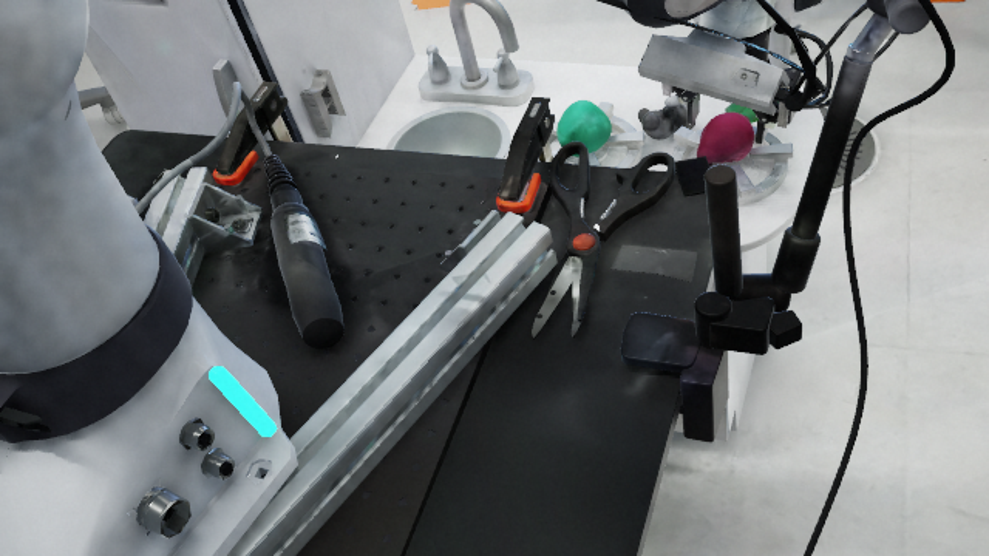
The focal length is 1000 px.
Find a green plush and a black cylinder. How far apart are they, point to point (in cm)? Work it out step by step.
Green plush: pixel (594, 124), depth ≈ 113.9 cm
Black cylinder: pixel (314, 277), depth ≈ 72.3 cm
Gap across the image ≈ 30.1 cm
Depth gap = 113.9 − 72.3 = 41.6 cm
Distance = √(gap across the image² + depth gap²) = √(30.1² + 41.6²) = 51.3 cm
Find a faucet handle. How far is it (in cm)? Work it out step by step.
Position in the image: (442, 70)
Edges: (433, 44), (441, 84)
Apparent size = √((441 − 433)² + (84 − 44)²) = 41 px
True size ≈ 5.4 cm
Distance = focal length × true size / apparent size = 1000 × 5.4 / 41 = 131.7 cm
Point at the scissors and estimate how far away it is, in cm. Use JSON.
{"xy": [581, 244], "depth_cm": 73.1}
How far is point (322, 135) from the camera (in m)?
1.213
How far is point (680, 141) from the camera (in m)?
1.159
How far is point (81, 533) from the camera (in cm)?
50.8
